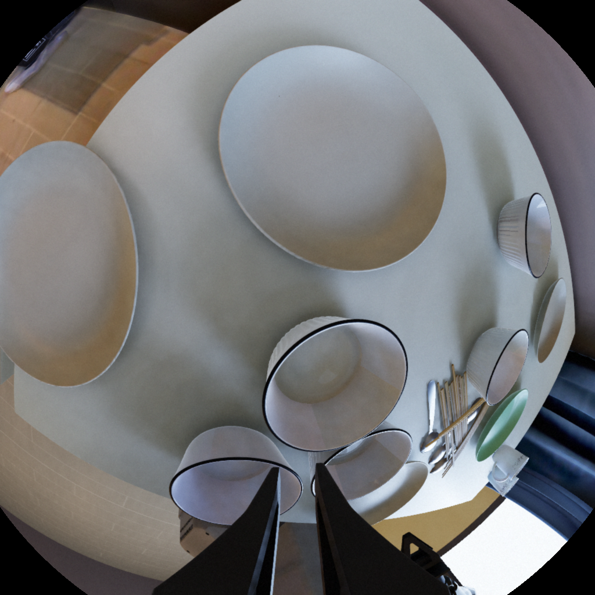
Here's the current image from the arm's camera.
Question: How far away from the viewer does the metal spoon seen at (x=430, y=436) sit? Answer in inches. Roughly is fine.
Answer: approx. 12 in

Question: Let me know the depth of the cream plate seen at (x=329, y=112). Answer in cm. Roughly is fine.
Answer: approx. 17 cm

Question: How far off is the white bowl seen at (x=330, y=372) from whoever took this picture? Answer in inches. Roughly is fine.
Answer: approx. 9 in

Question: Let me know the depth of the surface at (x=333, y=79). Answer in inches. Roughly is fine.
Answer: approx. 6 in

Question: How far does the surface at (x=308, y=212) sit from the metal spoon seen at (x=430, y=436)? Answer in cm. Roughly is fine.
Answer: approx. 35 cm

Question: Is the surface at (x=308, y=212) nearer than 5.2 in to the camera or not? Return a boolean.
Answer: false

